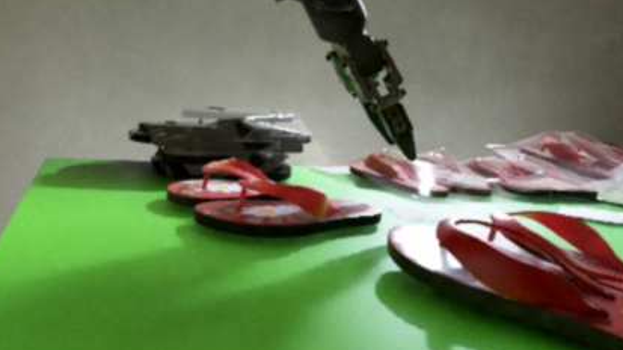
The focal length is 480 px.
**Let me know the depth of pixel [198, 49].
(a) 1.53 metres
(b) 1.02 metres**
b

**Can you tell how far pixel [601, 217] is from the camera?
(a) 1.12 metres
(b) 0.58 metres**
b

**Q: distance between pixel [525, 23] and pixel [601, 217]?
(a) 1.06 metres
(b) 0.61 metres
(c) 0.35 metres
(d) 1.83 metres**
a

